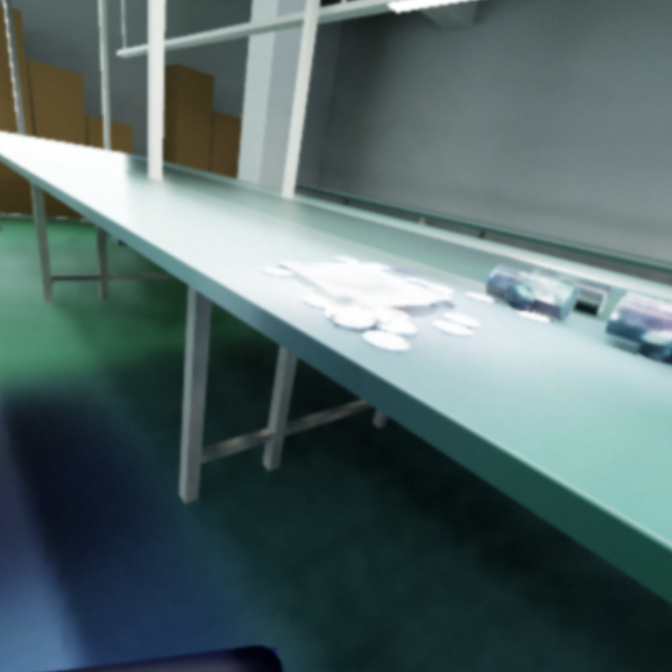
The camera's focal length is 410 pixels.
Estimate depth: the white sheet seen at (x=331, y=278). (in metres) 0.498 m
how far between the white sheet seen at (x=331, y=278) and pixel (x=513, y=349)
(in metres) 0.216 m
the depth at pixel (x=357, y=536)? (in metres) 1.133 m
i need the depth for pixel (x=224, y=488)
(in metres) 1.203 m
